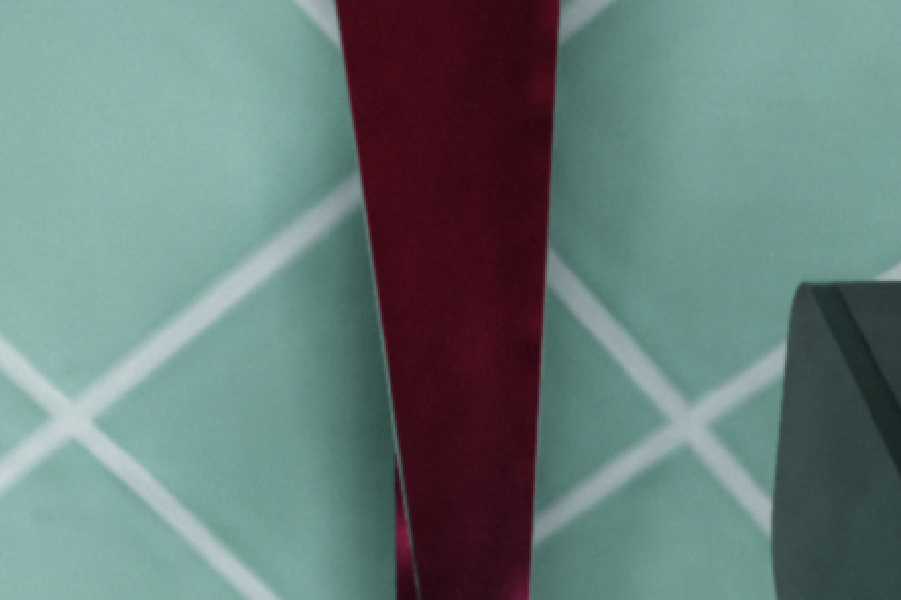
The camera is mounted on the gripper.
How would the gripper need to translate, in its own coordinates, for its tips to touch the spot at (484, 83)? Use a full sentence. Reaching the spot at (484, 83) means the fingers travel 0.010 m right, 0.014 m up and 0.029 m forward.
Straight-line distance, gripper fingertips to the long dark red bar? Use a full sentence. Distance from the claw tips to the long dark red bar is estimated at 0.035 m.
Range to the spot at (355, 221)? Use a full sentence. The camera depth at the spot at (355, 221) is 0.150 m.
